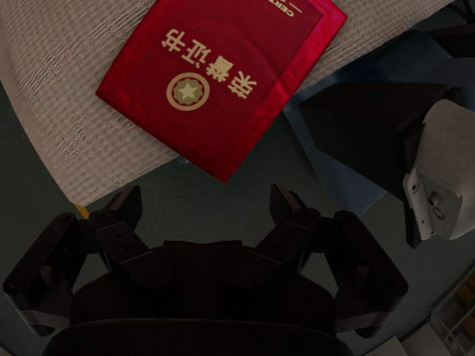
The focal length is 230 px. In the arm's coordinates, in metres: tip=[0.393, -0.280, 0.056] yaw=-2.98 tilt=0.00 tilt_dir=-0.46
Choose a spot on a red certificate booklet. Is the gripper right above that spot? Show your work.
Red certificate booklet: at (173, 73)
Where the gripper would land: (206, 163)
Offset right in the image ≈ -0.029 m
Offset up in the image ≈ 0.086 m
Image right, in the arm's axes = (cos(yaw), sin(yaw)) = (cos(-2.98), sin(-2.98)) = (-0.987, -0.161)
Image up, in the arm's axes = (-sin(yaw), cos(yaw)) = (0.161, -0.987)
Move = offset right × image right + offset up × image up = -0.029 × (-0.987, -0.161) + 0.086 × (0.161, -0.987) = (0.042, -0.080) m
Target = tip + move = (0.393, -0.280) + (0.042, -0.080) = (0.435, -0.360) m
Distance to move = √(0.042² + (-0.080)²) = 0.090 m
Lined up (within 0.02 m)? 0.090 ≥ 0.02, so no
